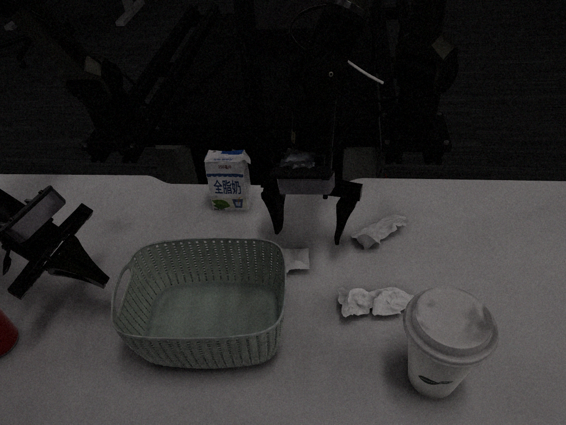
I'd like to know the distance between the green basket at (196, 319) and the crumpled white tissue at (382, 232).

31.2 cm

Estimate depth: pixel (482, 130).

218.2 cm

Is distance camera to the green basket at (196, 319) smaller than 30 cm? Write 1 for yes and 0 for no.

0

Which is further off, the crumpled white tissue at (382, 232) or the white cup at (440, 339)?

The crumpled white tissue

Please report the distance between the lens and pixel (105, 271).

70.0 cm

